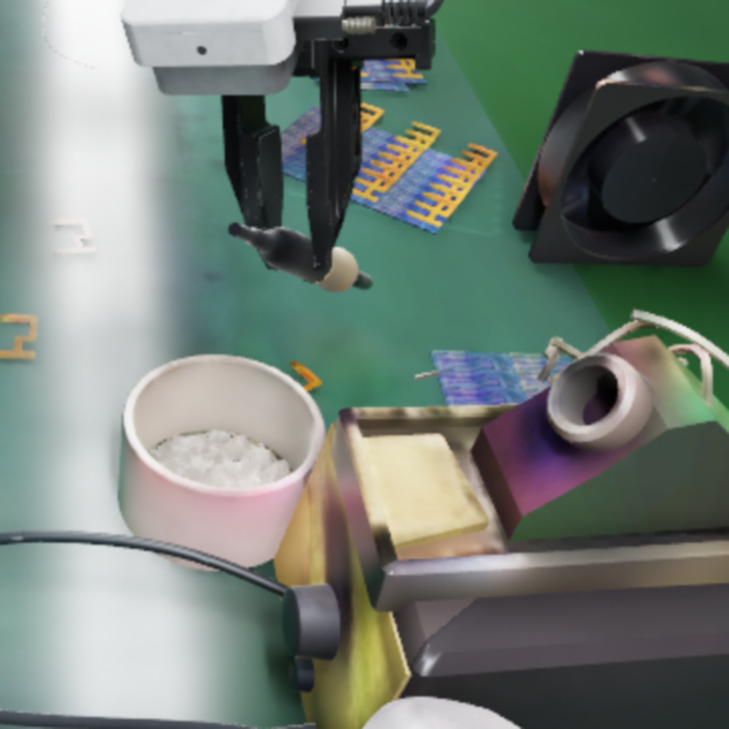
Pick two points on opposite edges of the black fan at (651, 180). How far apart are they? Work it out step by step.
Real size ≈ 12.8 cm
Edges: (643, 265), (663, 56)
Size in pixels = √((663 − 643)² + (265 − 56)²) = 210 px
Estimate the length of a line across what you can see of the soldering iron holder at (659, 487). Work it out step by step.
Real size ≈ 8.9 cm
Edges: (551, 338), (572, 591)
Size in pixels = √((572 − 551)² + (591 − 338)²) = 254 px
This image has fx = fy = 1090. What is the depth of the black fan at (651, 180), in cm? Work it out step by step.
Distance from the camera = focal length × real size / size in pixels = 1090 × 12.8 / 210 = 66.4 cm
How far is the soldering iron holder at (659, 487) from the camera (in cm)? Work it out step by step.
Distance from the camera = focal length × real size / size in pixels = 1090 × 8.9 / 254 = 38.2 cm
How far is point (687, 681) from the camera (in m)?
0.369
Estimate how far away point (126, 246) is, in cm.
62.8
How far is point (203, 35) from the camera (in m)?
0.307
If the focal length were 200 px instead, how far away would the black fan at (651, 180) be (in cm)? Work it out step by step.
Distance from the camera = focal length × real size / size in pixels = 200 × 12.8 / 210 = 12.2 cm
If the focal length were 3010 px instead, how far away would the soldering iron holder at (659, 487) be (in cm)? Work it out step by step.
Distance from the camera = focal length × real size / size in pixels = 3010 × 8.9 / 254 = 105.5 cm
